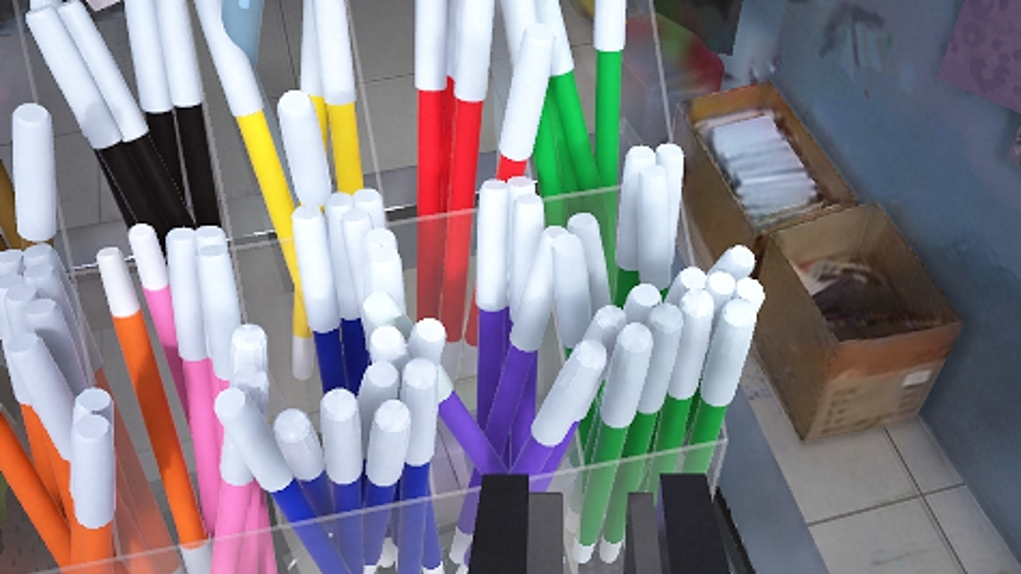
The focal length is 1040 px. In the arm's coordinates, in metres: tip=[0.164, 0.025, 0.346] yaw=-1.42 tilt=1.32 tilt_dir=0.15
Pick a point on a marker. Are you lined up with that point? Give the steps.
Marker: pixel (31, 173)
Where the gripper would land if lowered straight down: below the picture
Error right in the picture: about -0.133 m
Error up in the picture: about 0.151 m
Picture right, in the arm's axes = (cos(yaw), sin(yaw)) = (cos(-1.42), sin(-1.42)) = (0.150, -0.989)
Picture up, in the arm's axes = (-sin(yaw), cos(yaw)) = (0.989, 0.150)
Move = error right * picture right + error up * picture up = -0.133 * (0.150, -0.989) + 0.151 * (0.989, 0.150) = (0.129, 0.154) m
New position = tip + move = (0.164, 0.025) + (0.129, 0.154) = (0.293, 0.179) m
Length of the move = sqrt(0.129^2 + 0.154^2) = 0.201 m
Lined up (within 0.02 m)? 0.201 >= 0.02, so no
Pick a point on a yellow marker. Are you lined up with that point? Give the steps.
Yellow marker: pixel (342, 151)
Where the gripper would land if lowered straight down: below the picture
Error right in the picture: about -0.066 m
Error up in the picture: about 0.199 m
Picture right, in the arm's axes = (cos(yaw), sin(yaw)) = (cos(-1.42), sin(-1.42)) = (0.150, -0.989)
Picture up, in the arm's axes = (-sin(yaw), cos(yaw)) = (0.989, 0.150)
Move = error right * picture right + error up * picture up = -0.066 * (0.150, -0.989) + 0.199 * (0.989, 0.150) = (0.187, 0.095) m
New position = tip + move = (0.164, 0.025) + (0.187, 0.095) = (0.351, 0.120) m
Length of the move = sqrt(0.187^2 + 0.095^2) = 0.210 m
Lined up (within 0.02 m)? 0.210 >= 0.02, so no
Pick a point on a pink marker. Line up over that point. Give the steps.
Pink marker: pixel (162, 312)
Where the gripper would land if lowered straight down: below the picture
Error right in the picture: about -0.113 m
Error up in the picture: about 0.144 m
Picture right, in the arm's axes = (cos(yaw), sin(yaw)) = (cos(-1.42), sin(-1.42)) = (0.150, -0.989)
Picture up, in the arm's axes = (-sin(yaw), cos(yaw)) = (0.989, 0.150)
Move = error right * picture right + error up * picture up = -0.113 * (0.150, -0.989) + 0.144 * (0.989, 0.150) = (0.125, 0.133) m
New position = tip + move = (0.164, 0.025) + (0.125, 0.133) = (0.289, 0.158) m
Length of the move = sqrt(0.125^2 + 0.133^2) = 0.183 m
Lined up to begin with (within 0.02 m)? 0.183 >= 0.02, so no
